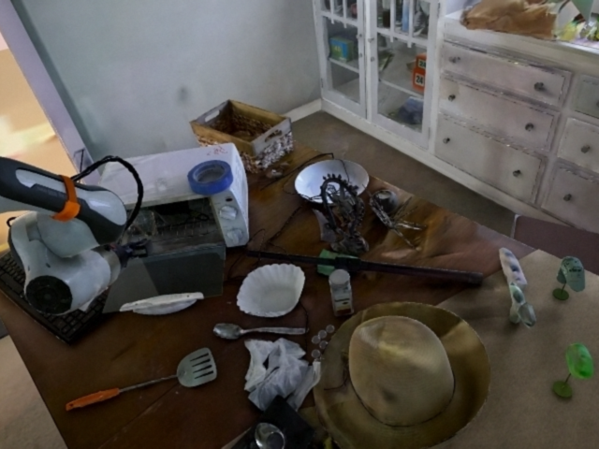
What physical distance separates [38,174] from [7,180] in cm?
5.7

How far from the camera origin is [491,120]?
2131 mm

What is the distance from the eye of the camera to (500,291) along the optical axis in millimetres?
973

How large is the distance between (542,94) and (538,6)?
13.88 inches

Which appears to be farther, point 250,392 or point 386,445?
point 250,392

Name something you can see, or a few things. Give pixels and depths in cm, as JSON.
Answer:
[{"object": "drawer", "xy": [547, 88], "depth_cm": 182.6}, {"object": "white plastic bag", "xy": [291, 361], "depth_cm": 88.9}, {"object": "long black rod", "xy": [366, 267], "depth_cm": 103.4}, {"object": "hat", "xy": [372, 391], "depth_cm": 72.7}, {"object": "wooden crate", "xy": [273, 130], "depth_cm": 142.6}, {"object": "white cabinet", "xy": [408, 73], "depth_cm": 247.8}]

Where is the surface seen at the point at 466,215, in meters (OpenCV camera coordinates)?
(0.880, -0.047, 2.296)

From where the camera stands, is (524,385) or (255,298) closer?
(524,385)

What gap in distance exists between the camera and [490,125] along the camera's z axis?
2156mm

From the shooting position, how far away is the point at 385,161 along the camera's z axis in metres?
2.759

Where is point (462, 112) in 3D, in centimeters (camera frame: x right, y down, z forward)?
(84.6, -57.9, 225.8)

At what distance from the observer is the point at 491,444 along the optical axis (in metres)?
0.740

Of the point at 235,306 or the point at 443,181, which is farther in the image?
the point at 443,181

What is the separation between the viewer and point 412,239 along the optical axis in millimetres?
1134

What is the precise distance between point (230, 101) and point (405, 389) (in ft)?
4.045

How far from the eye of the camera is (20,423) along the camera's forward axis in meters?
1.731

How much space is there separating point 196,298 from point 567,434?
779 millimetres

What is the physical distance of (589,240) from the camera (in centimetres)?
147.3
